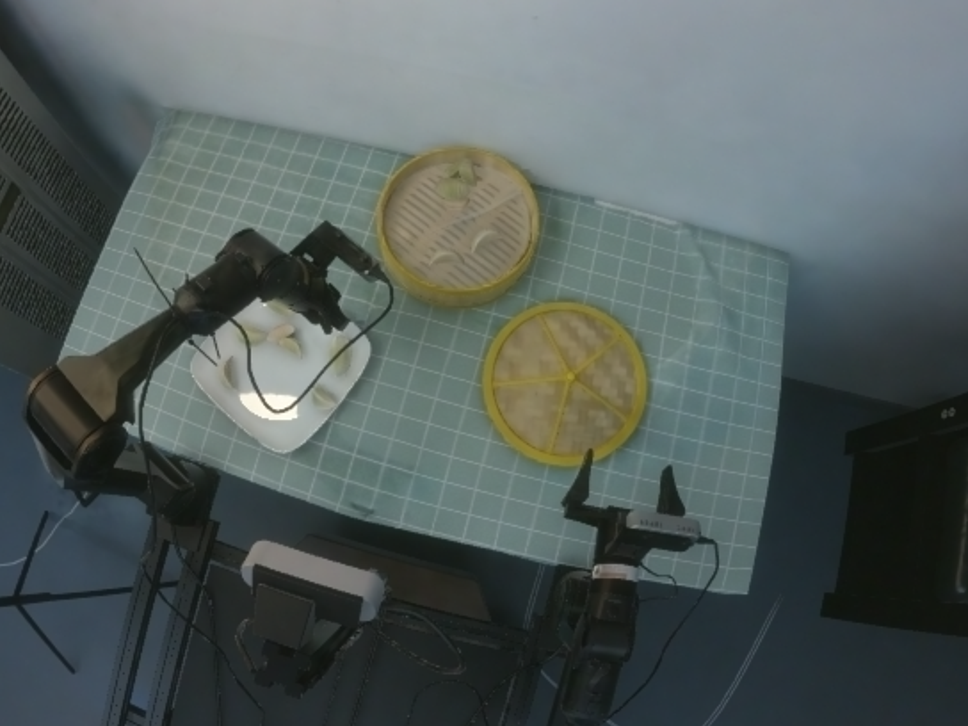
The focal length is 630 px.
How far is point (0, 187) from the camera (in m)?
1.00
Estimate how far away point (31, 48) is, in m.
1.03
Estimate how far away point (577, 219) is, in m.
1.07
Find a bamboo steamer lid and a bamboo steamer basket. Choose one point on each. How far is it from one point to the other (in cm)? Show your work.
Bamboo steamer lid: pixel (554, 378), depth: about 92.8 cm
Bamboo steamer basket: pixel (463, 294), depth: about 94.7 cm
Gap across the image: about 18.4 cm
Depth gap = 94.7 - 92.8 = 1.9 cm
Total distance = sqrt(gap across the image^2 + depth gap^2) = sqrt(18.4^2 + 1.9^2) = 18.5 cm
